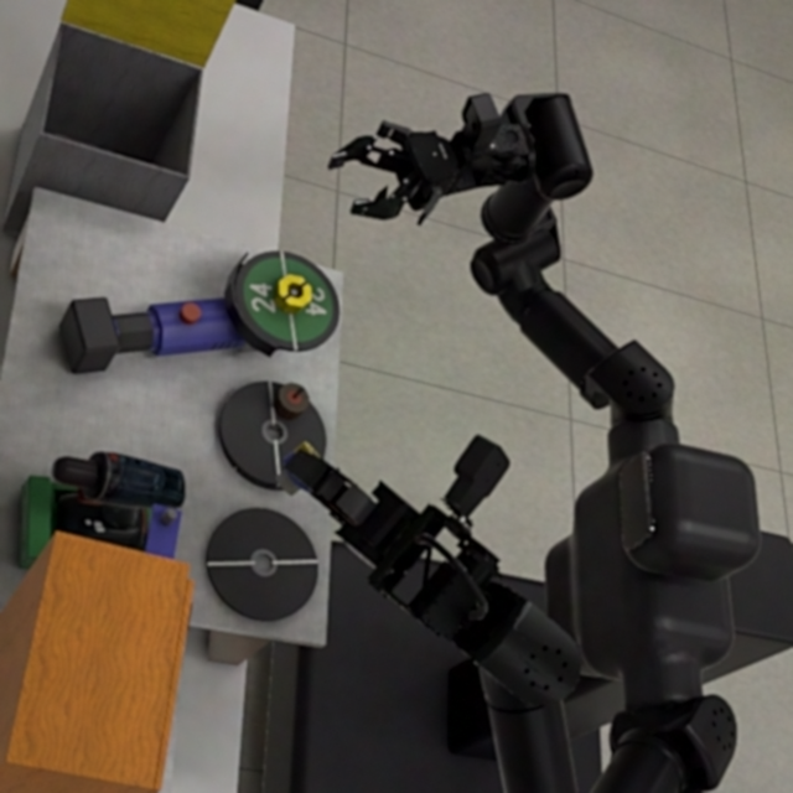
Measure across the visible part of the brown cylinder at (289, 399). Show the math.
True span ≈ 4.0 cm
Edge pixels: (278, 390), (303, 411)
Span in pixels = √((303 - 278)² + (411 - 390)²) = 33 px
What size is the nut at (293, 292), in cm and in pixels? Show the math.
True span ≈ 4.8 cm
Edge pixels: (278, 307), (305, 281)
Span in pixels = √((305 - 278)² + (307 - 281)²) = 37 px
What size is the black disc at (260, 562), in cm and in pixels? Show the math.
True span ≈ 13.9 cm
Edge pixels: (220, 522), (303, 605)
Span in pixels = √((303 - 220)² + (605 - 522)²) = 117 px
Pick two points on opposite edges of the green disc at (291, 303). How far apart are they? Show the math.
True span ≈ 14.0 cm
Edge pixels: (248, 260), (328, 340)
Span in pixels = √((328 - 248)² + (340 - 260)²) = 113 px
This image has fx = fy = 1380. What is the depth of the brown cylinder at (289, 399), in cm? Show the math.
Distance from the camera = focal length × true span / span in pixels = 1380 × 4.0 / 33 = 167.3 cm
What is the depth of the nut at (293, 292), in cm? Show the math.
Distance from the camera = focal length × true span / span in pixels = 1380 × 4.8 / 37 = 179.0 cm
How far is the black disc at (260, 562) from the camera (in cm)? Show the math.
Distance from the camera = focal length × true span / span in pixels = 1380 × 13.9 / 117 = 163.9 cm
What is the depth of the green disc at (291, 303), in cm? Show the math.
Distance from the camera = focal length × true span / span in pixels = 1380 × 14.0 / 113 = 171.0 cm
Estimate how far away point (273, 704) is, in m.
2.474
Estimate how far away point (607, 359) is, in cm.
189.8
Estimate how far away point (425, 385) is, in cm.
308.9
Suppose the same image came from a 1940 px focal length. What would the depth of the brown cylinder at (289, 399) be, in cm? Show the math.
Distance from the camera = focal length × true span / span in pixels = 1940 × 4.0 / 33 = 235.2 cm
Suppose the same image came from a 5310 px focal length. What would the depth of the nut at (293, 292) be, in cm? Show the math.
Distance from the camera = focal length × true span / span in pixels = 5310 × 4.8 / 37 = 688.9 cm
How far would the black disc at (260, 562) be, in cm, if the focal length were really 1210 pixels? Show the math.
Distance from the camera = focal length × true span / span in pixels = 1210 × 13.9 / 117 = 143.8 cm
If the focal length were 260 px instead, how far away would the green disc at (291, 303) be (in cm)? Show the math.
Distance from the camera = focal length × true span / span in pixels = 260 × 14.0 / 113 = 32.2 cm
